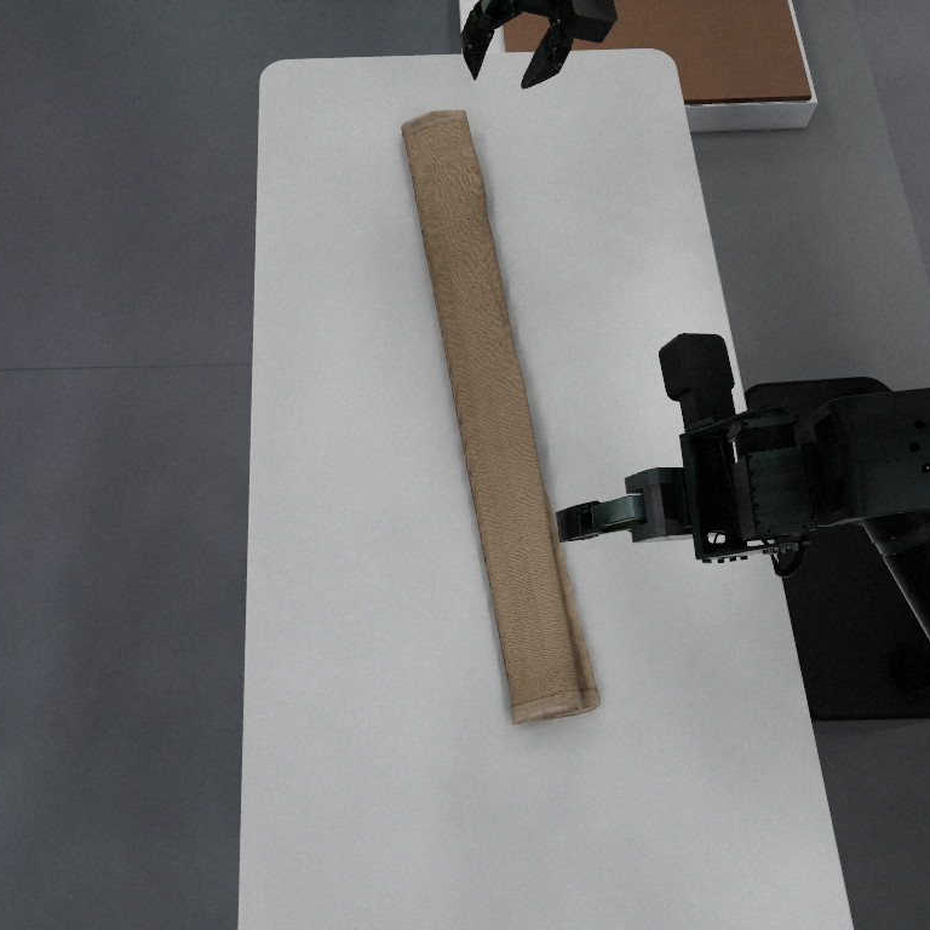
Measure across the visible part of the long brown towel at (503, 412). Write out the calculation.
Actual size: about 8.5 cm
Edge pixels: (457, 422), (529, 408)
Size in the image = sqrt((529 - 457)^2 + (422 - 408)^2) = 73 px
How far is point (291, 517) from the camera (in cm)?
98.3
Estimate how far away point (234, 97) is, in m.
2.207
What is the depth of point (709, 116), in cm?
216.0
